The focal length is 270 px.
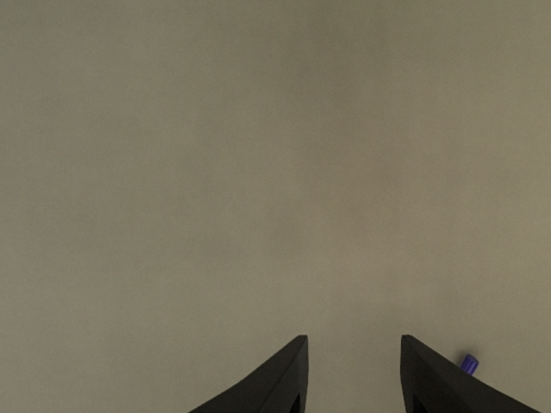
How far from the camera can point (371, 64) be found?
102mm

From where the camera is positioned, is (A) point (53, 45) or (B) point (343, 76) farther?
(A) point (53, 45)

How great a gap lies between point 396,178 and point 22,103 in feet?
0.53

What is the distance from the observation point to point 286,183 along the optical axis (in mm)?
120

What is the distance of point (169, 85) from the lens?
128mm

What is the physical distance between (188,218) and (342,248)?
0.231 ft

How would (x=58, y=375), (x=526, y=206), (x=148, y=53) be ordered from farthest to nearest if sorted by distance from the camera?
(x=58, y=375) > (x=148, y=53) > (x=526, y=206)

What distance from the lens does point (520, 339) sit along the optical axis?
10.0 centimetres

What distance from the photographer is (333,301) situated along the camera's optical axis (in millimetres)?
123

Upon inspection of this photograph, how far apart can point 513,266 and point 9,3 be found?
239 millimetres

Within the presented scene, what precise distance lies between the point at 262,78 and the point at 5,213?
0.432 feet

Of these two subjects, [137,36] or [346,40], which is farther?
[137,36]

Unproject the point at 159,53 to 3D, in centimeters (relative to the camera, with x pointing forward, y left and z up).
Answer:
(12.7, 4.2, 6.3)

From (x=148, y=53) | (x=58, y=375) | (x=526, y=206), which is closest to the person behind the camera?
(x=526, y=206)

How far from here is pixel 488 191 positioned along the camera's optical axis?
9.5 cm

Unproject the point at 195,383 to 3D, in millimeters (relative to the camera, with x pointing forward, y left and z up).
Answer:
(151, 33, -87)

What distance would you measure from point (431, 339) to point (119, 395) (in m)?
0.16

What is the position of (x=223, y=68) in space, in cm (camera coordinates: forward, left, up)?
(12.0, 1.7, 5.8)

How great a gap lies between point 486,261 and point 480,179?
3.8 centimetres

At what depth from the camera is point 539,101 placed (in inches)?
3.28

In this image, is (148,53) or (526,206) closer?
(526,206)

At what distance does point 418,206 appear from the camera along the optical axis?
4.13 inches

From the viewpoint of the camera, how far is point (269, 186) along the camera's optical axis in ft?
0.40
